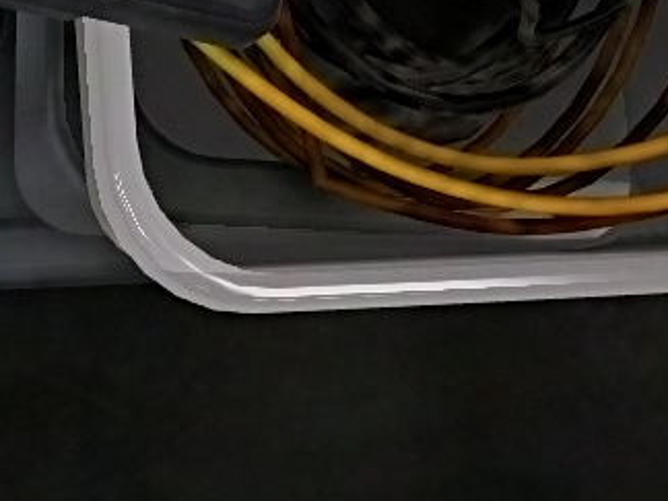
Find the depth of the point at (607, 209). Use millimeters. Leave out the unit. 658
How long would a straight line from the point at (607, 431) to the point at (11, 161) be? Use millimeters. Leave out the unit. 534
What is the true 3D distance from the point at (607, 209) to the point at (411, 407)? Use millimeters. Leave out the unit. 707
depth from camera for the point at (11, 161)
Use millimeters. Leave out the unit. 995
Of the point at (440, 137) and the point at (411, 407), which has the smaller depth? point at (440, 137)
